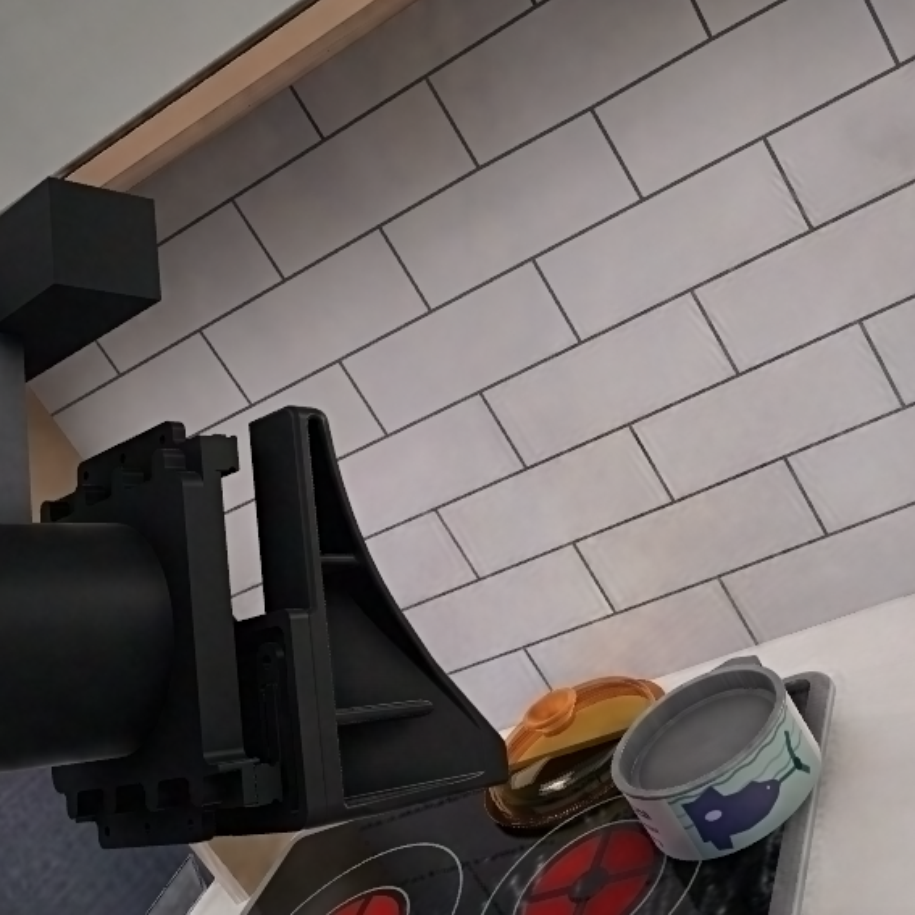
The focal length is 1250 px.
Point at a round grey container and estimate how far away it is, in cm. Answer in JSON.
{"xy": [728, 735], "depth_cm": 42.0}
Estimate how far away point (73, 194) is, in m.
0.278
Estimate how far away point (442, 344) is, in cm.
49.5
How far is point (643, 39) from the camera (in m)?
0.424
